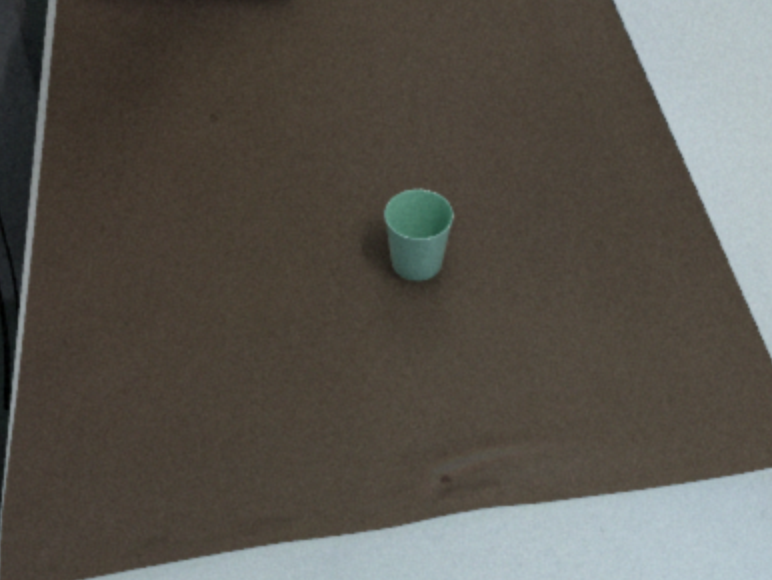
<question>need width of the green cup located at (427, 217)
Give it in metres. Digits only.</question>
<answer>0.07</answer>
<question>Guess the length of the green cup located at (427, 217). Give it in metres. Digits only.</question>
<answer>0.10</answer>
